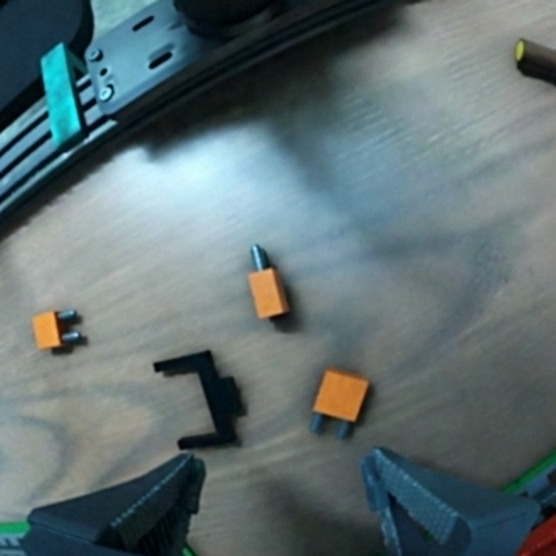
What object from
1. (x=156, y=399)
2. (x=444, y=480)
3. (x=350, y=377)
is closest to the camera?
(x=444, y=480)

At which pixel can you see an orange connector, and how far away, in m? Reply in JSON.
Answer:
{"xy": [270, 303], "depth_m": 0.176}

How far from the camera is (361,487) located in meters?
0.185

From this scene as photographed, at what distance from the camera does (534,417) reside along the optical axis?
170 mm

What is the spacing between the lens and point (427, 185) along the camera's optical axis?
188mm

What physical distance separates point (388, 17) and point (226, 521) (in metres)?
0.343

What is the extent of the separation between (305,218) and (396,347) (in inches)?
3.37

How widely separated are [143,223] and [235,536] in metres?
0.206

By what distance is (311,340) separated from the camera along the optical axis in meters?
0.194

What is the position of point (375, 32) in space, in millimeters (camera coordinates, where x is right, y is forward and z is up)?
(66, 198, 159)

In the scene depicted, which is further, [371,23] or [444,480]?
[371,23]

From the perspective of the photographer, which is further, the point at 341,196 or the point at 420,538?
the point at 341,196

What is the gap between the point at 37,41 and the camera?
58.4cm

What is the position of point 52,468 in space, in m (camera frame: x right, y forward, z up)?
(-0.166, 0.218, -0.150)

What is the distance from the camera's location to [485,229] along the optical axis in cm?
18.2

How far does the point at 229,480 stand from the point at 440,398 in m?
0.128

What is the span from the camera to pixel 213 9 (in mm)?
148

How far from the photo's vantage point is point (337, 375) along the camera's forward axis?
0.587 feet

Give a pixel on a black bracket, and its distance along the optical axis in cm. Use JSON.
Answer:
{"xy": [223, 398], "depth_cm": 19.2}
